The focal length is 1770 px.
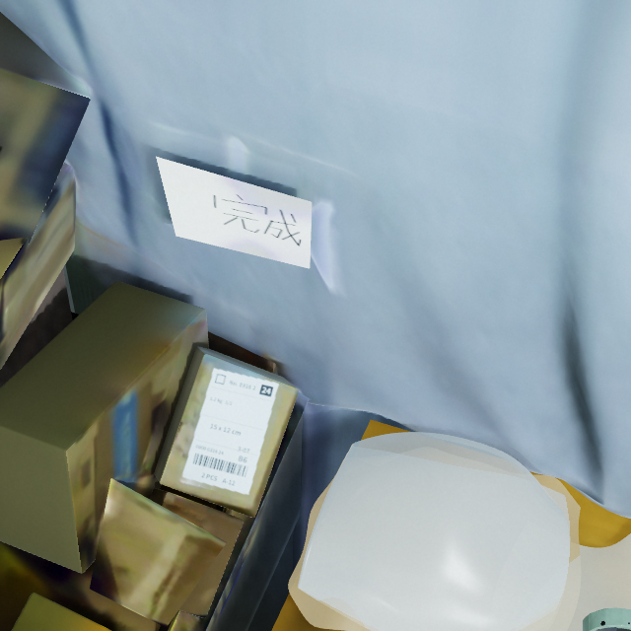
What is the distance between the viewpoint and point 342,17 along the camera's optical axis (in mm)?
1405

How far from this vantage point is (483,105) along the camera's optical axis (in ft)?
4.719

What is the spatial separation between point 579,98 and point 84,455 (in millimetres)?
652

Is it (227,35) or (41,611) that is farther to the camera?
(41,611)

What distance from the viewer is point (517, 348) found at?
1.770m

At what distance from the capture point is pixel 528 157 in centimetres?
147.8

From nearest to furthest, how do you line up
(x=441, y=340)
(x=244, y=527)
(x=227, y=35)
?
(x=227, y=35)
(x=441, y=340)
(x=244, y=527)

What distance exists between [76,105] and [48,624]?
54.4cm

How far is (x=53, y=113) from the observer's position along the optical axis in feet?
5.518

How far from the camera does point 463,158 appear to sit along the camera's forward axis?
4.967ft

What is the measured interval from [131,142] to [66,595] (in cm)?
51.9

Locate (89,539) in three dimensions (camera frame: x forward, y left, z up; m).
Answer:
(1.814, 0.232, -0.230)

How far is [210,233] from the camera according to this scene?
1.765 m

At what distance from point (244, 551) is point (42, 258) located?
0.437 m

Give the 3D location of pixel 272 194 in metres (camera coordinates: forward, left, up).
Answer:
(1.659, 0.040, 0.113)

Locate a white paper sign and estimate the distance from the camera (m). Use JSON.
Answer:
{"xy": [202, 198], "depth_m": 1.715}

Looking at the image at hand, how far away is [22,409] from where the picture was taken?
5.821ft

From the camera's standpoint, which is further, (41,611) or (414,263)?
(41,611)
